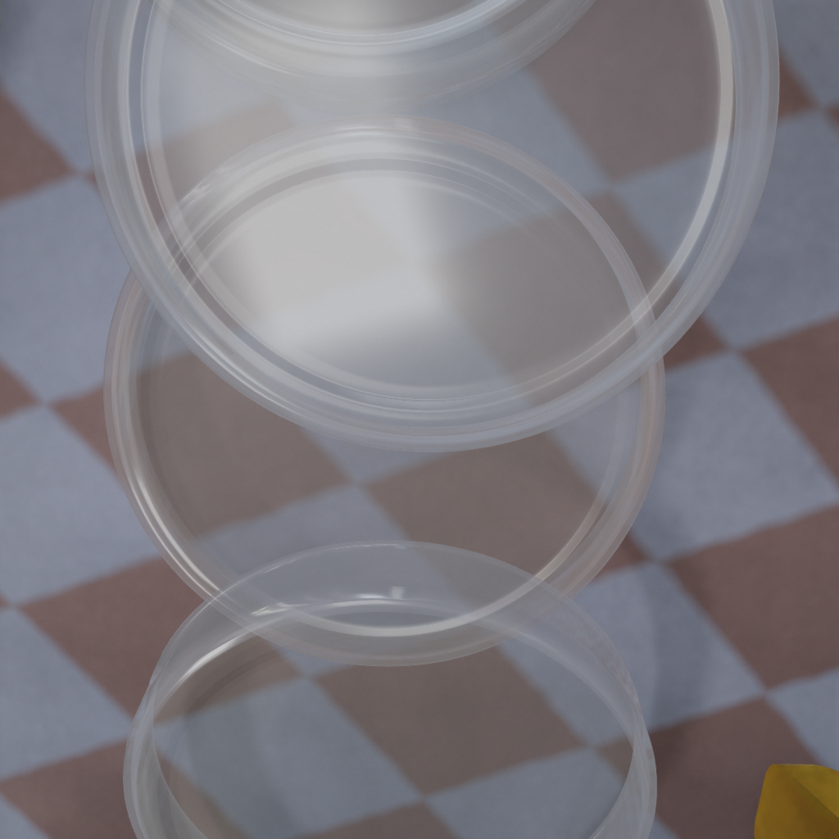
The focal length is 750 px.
Pixel (x=786, y=214) right of the gripper? Reply YES or NO.
=> YES.
Pixel (x=700, y=604) right of the gripper? Reply YES or NO.
=> YES.
Pixel (x=782, y=399) right of the gripper? Reply YES or NO.
=> YES.
Going 68 mm along the direction the fingers point: short of pixel (x=782, y=399) still? Reply YES or NO.
=> NO.
